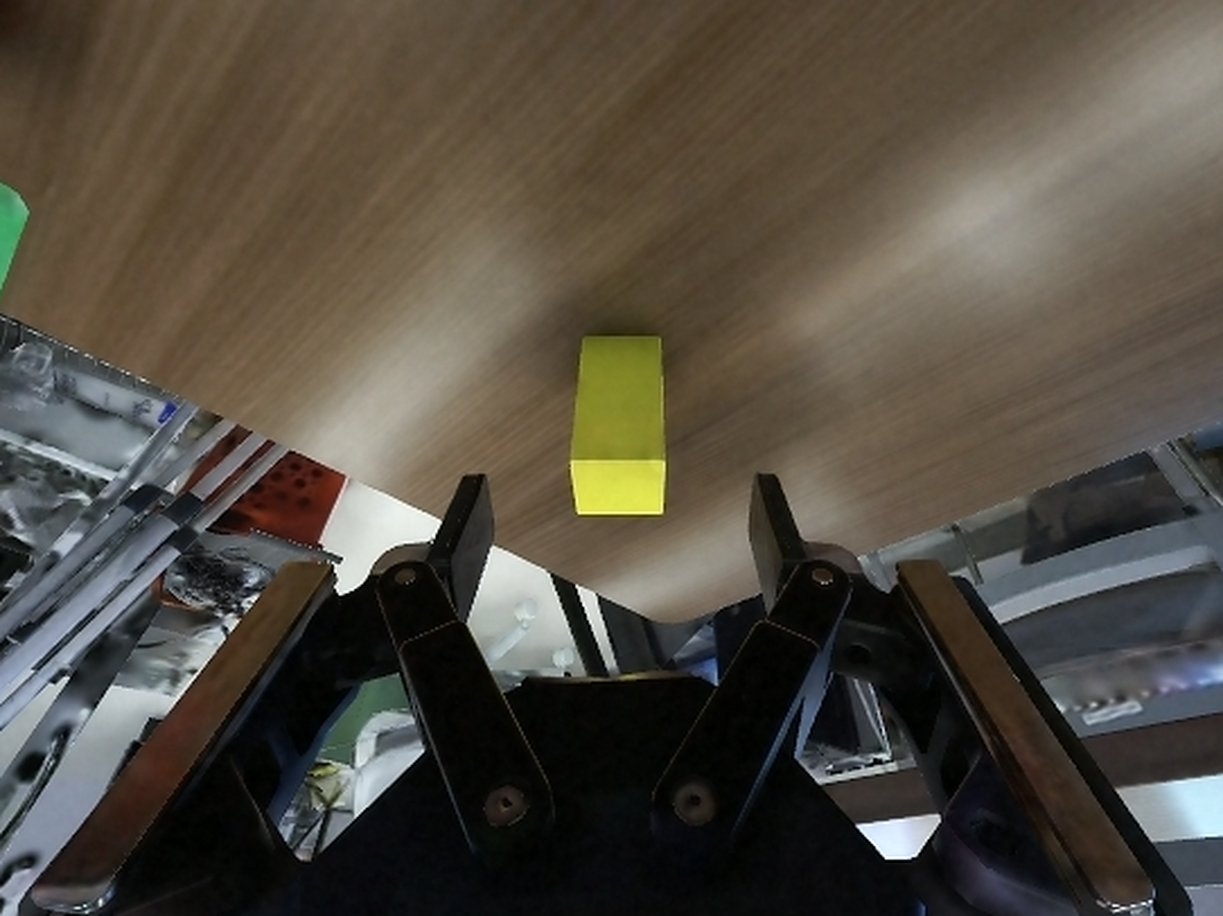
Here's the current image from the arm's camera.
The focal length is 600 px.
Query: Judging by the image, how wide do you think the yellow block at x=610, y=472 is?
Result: The true width of the yellow block at x=610, y=472 is 2.9 centimeters.
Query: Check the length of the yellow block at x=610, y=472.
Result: In the real world, the longest dimension of the yellow block at x=610, y=472 is about 6.5 centimeters.
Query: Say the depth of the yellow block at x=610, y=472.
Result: In this image, the depth of the yellow block at x=610, y=472 is roughly 18.6 centimeters.
